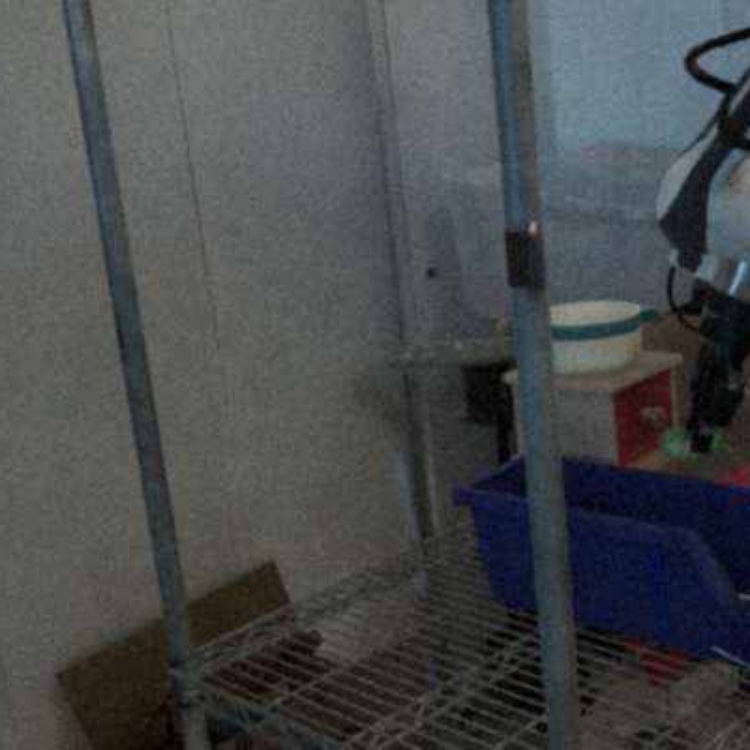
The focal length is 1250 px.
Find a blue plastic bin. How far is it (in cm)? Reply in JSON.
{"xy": [719, 539], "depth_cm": 126.6}
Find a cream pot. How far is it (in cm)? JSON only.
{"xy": [576, 342], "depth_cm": 137.1}
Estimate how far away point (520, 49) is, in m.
0.794
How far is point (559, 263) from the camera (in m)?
2.106
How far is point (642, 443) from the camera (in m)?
1.403
